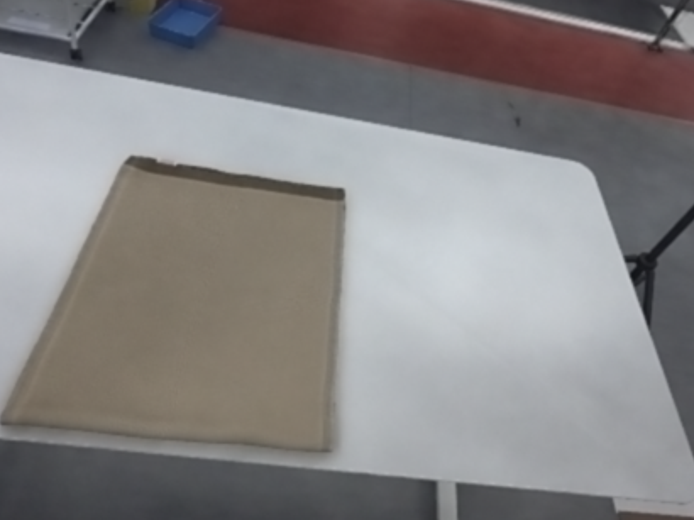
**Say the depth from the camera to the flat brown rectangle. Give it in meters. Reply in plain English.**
Approximately 0.63 m.

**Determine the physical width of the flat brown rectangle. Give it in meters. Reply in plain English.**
It's about 0.33 m across.

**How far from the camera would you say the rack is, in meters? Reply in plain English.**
It's roughly 2.17 m from the lens.

